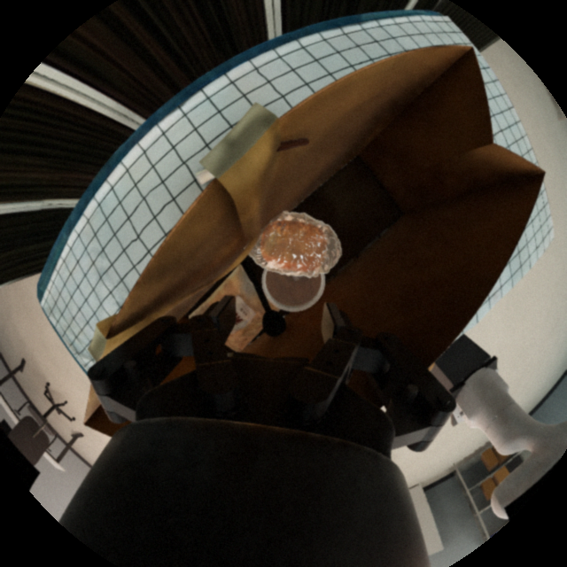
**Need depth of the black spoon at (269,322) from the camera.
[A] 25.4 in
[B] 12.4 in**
B

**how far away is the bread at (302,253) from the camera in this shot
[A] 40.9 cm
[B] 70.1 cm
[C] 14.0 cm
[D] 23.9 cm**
D

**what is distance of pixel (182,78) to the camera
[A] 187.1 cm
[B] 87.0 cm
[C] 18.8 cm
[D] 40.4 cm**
D

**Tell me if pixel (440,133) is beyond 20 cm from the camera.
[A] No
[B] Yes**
A

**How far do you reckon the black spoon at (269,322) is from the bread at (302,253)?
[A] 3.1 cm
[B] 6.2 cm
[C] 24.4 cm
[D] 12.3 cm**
D

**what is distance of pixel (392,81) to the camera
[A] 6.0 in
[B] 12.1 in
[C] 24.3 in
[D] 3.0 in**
D

